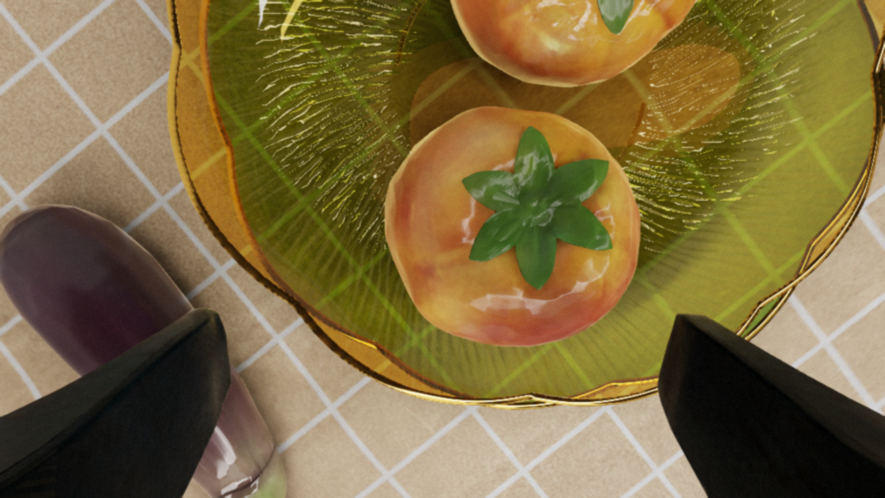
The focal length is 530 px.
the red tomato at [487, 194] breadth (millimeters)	78
